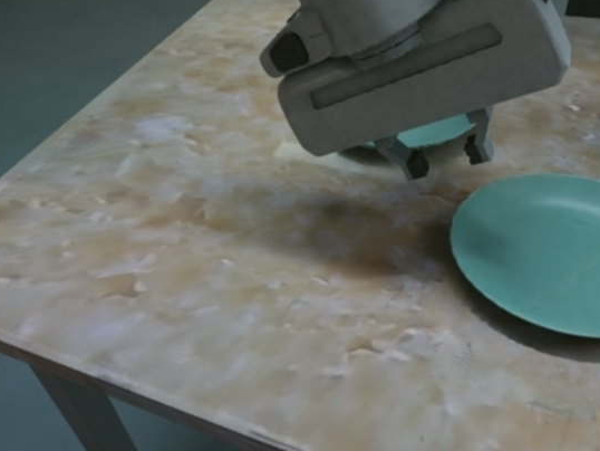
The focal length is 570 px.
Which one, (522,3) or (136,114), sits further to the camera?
(136,114)

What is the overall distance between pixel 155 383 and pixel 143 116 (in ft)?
1.222

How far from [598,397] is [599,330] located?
0.149ft

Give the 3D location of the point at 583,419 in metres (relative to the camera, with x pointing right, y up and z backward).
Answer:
(0.176, -0.120, -0.356)

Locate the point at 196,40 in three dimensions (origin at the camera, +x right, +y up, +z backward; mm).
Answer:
(-147, 262, -820)

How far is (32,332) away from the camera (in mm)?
439

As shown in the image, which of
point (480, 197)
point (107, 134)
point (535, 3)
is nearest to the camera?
point (535, 3)

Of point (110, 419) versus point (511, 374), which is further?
point (110, 419)

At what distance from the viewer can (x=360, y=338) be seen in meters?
0.413

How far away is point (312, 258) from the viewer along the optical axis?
0.477 m

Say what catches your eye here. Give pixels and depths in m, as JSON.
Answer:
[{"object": "green plate", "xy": [548, 255], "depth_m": 0.455}]

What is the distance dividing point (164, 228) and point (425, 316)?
0.802 feet

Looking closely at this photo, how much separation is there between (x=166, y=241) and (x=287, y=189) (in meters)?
0.124

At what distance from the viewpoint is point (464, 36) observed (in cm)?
36.5

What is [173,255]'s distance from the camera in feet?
1.616

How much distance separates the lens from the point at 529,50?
35.3 centimetres

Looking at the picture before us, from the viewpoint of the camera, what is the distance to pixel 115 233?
519 mm

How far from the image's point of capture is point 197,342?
42.1cm
